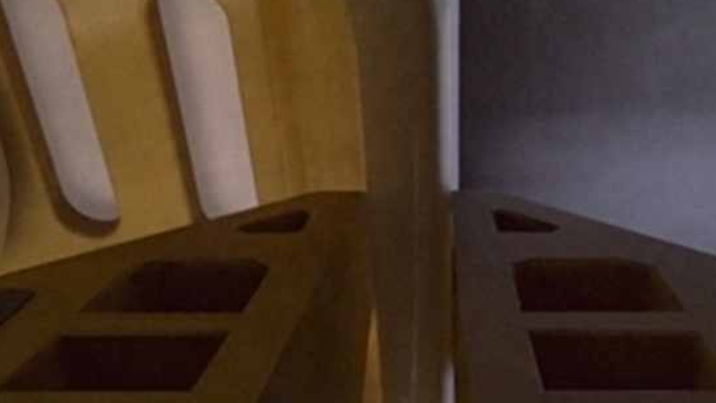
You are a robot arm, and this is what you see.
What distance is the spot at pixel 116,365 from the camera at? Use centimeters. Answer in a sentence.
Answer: The spot at pixel 116,365 sits 6.4 centimeters from the camera.
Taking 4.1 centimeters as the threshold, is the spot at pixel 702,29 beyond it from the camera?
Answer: yes
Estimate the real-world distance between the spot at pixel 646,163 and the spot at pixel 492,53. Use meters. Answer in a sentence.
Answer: The direct distance between the spot at pixel 646,163 and the spot at pixel 492,53 works out to 0.024 meters.
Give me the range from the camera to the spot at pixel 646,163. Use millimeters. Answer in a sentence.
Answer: Seen from the camera, the spot at pixel 646,163 lies at a depth of 112 millimeters.
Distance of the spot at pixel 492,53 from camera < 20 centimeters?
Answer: yes
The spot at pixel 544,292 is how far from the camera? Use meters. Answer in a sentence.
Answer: From where the picture was taken, the spot at pixel 544,292 is about 0.073 meters away.
